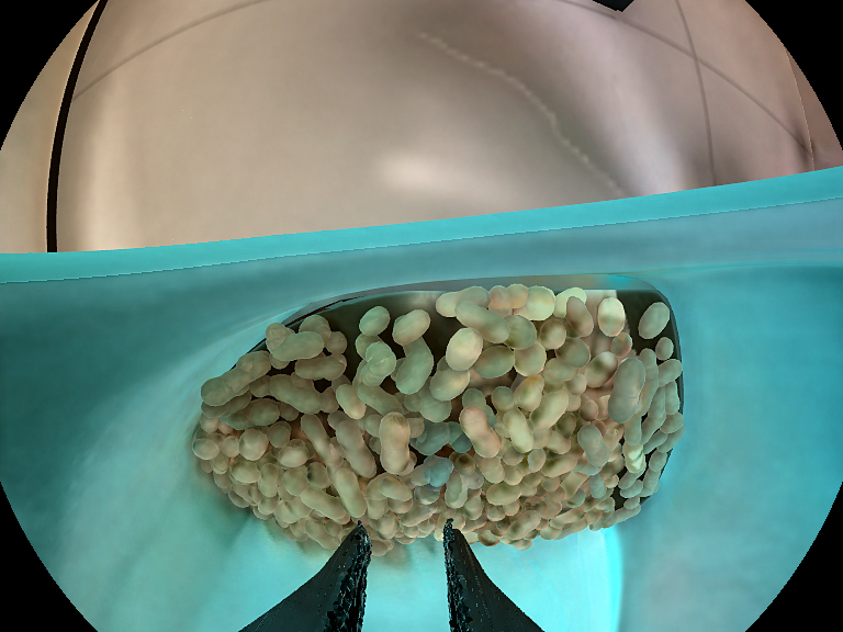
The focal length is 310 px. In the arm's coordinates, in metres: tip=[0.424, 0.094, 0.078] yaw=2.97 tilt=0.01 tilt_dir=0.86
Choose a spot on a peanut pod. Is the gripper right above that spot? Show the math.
Peanut pod: at (620, 412)
Where the gripper would land: (412, 435)
Offset right in the image ≈ 0.105 m
Offset up in the image ≈ 0.027 m
Image right, in the arm's axes = (cos(yaw), sin(yaw)) = (cos(2.97), sin(2.97)) = (-0.985, 0.171)
Image up, in the arm's axes = (-sin(yaw), cos(yaw)) = (-0.171, -0.985)
Move = offset right · image right + offset up · image up = 0.105 · (-0.985, 0.171) + 0.027 · (-0.171, -0.985) = (-0.108, -0.009) m
Goal = tip + move = (0.424, 0.094) + (-0.108, -0.009) = (0.316, 0.085) m
Length of the move = √((-0.108)² + (-0.009)²) = 0.108 m
Lined up (within 0.02 m)? 0.108 ≥ 0.02, so no
